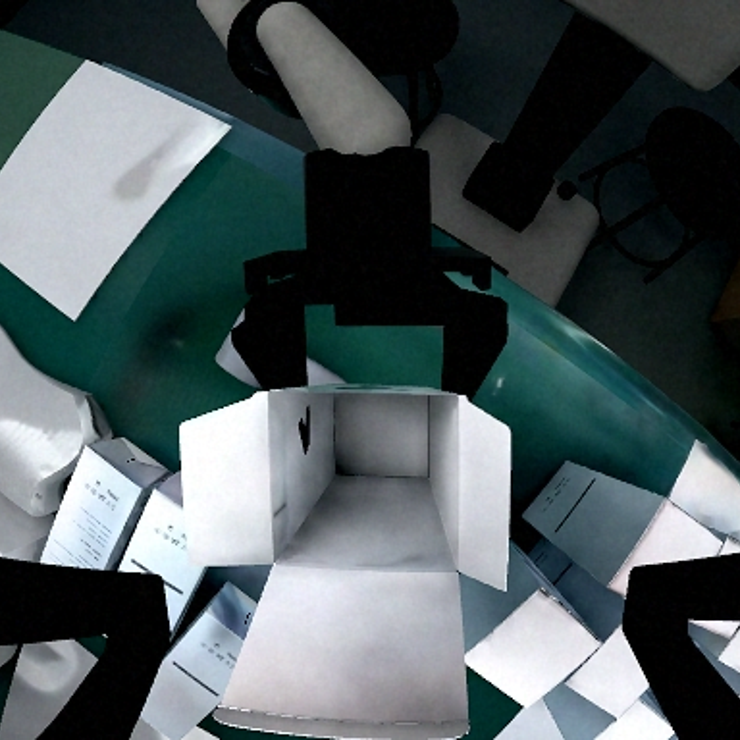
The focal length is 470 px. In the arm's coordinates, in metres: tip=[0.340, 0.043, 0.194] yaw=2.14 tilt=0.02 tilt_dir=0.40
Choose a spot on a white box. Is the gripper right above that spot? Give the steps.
White box: pixel (648, 523)
Where the gripper would land: (380, 439)
Gap right in the image ≈ 0.168 m
Gap up in the image ≈ -0.048 m
Image right, in the arm's axes = (cos(yaw), sin(yaw)) = (cos(2.14), sin(2.14)) = (-0.539, 0.842)
Image up, in the arm's axes = (-sin(yaw), cos(yaw)) = (-0.842, -0.539)
Move = gap right * image right + gap up * image up = 0.168 * (-0.539, 0.842) + (-0.048) * (-0.842, -0.539) = (-0.050, 0.167) m
Goal = tip + move = (0.340, 0.043) + (-0.050, 0.167) = (0.290, 0.210) m
Distance to move = sqrt((-0.050)^2 + 0.167^2) = 0.174 m
Lined up (within 0.02 m)? 0.174 >= 0.02, so no
